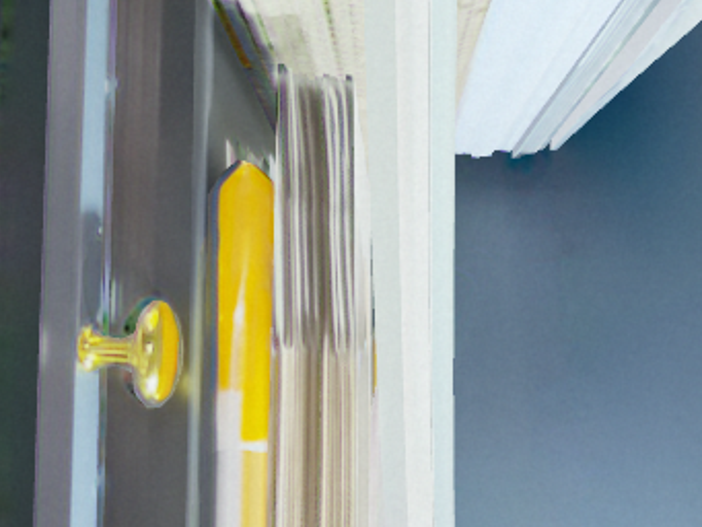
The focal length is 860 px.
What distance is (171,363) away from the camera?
0.701 ft

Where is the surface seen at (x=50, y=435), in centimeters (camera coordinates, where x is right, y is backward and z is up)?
(-7.4, -20.8, -4.2)

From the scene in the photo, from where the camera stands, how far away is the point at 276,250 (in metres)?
0.245

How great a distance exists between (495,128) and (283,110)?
0.235 metres

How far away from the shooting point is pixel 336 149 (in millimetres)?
244

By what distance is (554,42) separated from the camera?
1.111 ft

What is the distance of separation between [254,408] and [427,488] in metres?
0.159

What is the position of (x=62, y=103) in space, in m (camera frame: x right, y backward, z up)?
(-0.071, -0.217, 0.039)

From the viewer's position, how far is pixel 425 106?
0.068 metres

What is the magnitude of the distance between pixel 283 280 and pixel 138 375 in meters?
0.052

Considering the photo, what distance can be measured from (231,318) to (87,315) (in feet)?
0.133

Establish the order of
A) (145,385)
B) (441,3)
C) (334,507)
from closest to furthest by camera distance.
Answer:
(441,3) < (145,385) < (334,507)

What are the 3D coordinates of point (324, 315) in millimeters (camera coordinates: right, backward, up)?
(-8, -240, -15)

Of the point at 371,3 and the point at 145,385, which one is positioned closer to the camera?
the point at 371,3

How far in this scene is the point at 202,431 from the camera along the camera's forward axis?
245 millimetres

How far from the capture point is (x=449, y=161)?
72mm

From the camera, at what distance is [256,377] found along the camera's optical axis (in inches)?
9.34

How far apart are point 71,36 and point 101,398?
9.5 centimetres

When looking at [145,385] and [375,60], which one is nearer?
[375,60]

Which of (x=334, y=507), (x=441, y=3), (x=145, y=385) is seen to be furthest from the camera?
(x=334, y=507)

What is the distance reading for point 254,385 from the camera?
0.777 feet

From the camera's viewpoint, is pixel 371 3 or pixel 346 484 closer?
pixel 371 3

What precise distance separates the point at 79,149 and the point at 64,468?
0.260ft
